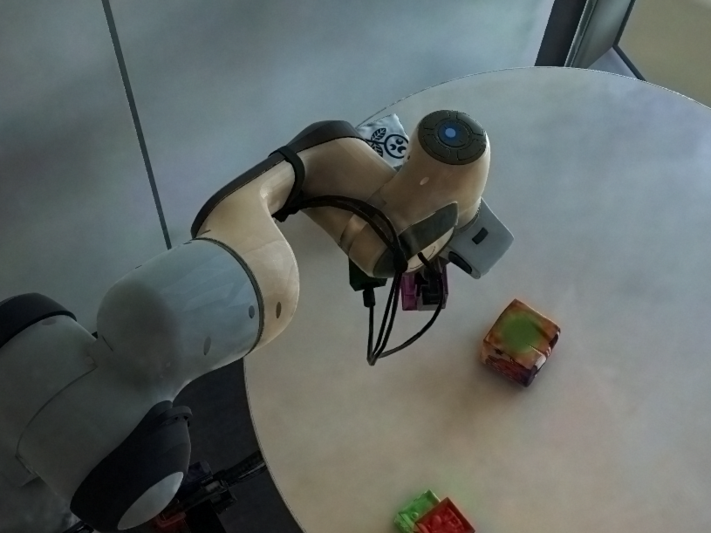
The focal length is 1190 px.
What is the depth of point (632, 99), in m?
1.831
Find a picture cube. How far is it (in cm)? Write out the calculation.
Pixel: (509, 343)
Edges: (500, 373), (538, 313)
Size in the image = √((538 − 500)² + (373 − 313)²) = 71 px
True size ≈ 10.1 cm
Depth = focal length × true size ÷ size in the image = 1190 × 10.1 ÷ 71 = 169.3 cm
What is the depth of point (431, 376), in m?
1.663
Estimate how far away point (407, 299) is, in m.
1.488
